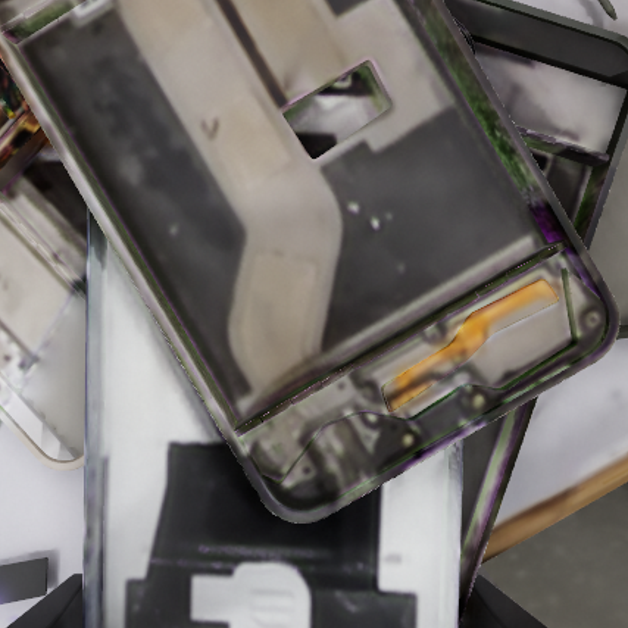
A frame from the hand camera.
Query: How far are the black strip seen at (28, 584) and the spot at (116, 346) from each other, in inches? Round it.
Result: Approximately 3 in.
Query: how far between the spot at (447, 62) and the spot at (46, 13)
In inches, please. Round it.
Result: Approximately 3 in.
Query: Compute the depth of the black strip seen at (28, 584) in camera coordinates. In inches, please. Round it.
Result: Approximately 4 in.
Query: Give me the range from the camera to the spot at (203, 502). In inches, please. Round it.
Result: Approximately 4 in.
